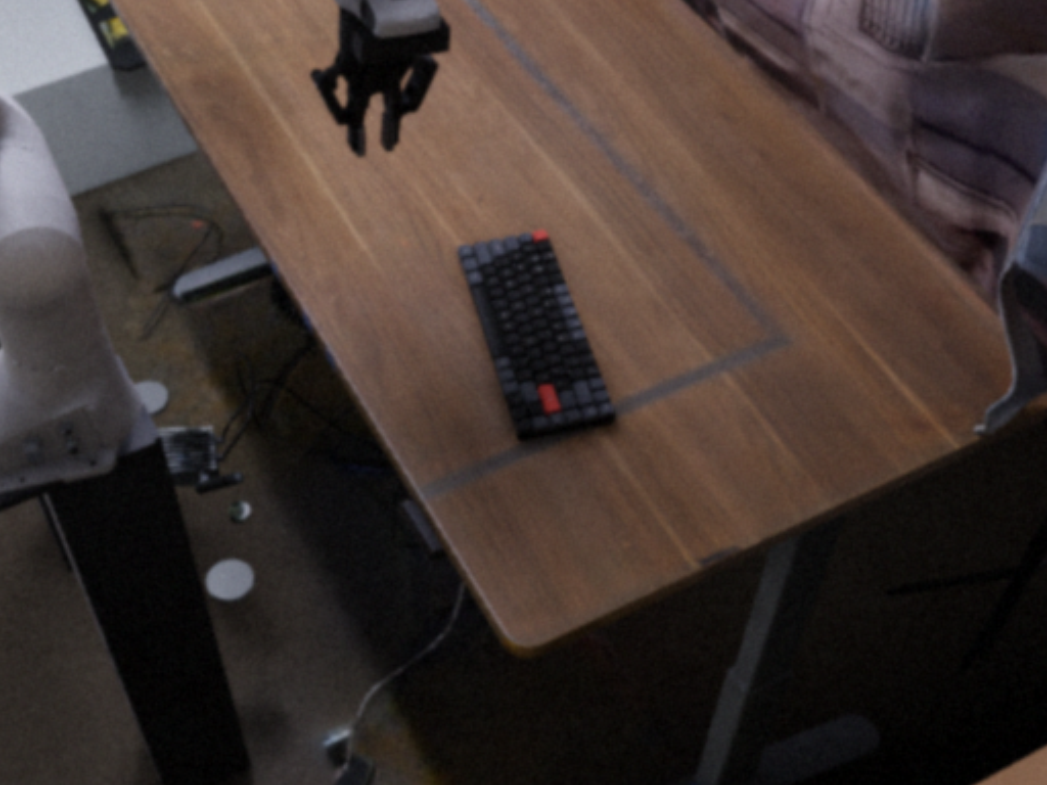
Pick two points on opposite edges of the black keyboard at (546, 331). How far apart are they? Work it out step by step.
Physical size: about 11.6 cm
Edge pixels: (489, 350), (580, 321)
Size in the image = sqrt((580 - 489)^2 + (350 - 321)^2) = 96 px
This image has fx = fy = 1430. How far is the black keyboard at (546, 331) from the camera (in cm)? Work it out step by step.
Depth = focal length * physical size / size in the image = 1430 * 11.6 / 96 = 172.8 cm
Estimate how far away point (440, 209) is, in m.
1.840
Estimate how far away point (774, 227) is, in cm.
180.8
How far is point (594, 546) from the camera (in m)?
1.526
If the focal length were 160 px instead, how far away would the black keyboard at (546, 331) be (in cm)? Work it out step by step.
Depth = focal length * physical size / size in the image = 160 * 11.6 / 96 = 19.3 cm
